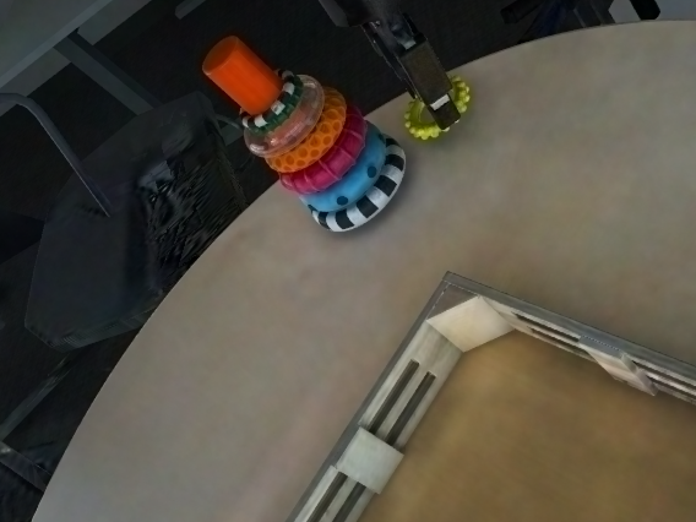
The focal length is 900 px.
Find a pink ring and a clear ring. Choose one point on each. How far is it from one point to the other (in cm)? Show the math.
Pink ring: pixel (340, 151), depth ≈ 77.0 cm
Clear ring: pixel (299, 119), depth ≈ 74.5 cm
Difference in the image plane ≈ 3.9 cm
Depth difference = 77.0 - 74.5 = 2.5 cm
Straight-line distance = sqrt(difference in the image plane^2 + depth difference^2) = sqrt(3.9^2 + 2.5^2) = 4.6 cm
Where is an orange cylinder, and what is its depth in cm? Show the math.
Position in the image: (235, 60)
Opposite edges: (212, 47), (273, 103)
Span in the image = sqrt((273 - 212)^2 + (103 - 47)^2) = 83 px
Actual span ≈ 6.6 cm
Distance from the camera = focal length * actual span / span in the image = 900 * 6.6 / 83 = 71.6 cm
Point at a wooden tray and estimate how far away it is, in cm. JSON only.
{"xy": [515, 395], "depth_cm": 61.1}
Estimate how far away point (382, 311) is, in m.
0.743
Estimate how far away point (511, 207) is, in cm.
72.1
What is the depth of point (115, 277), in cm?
177.2
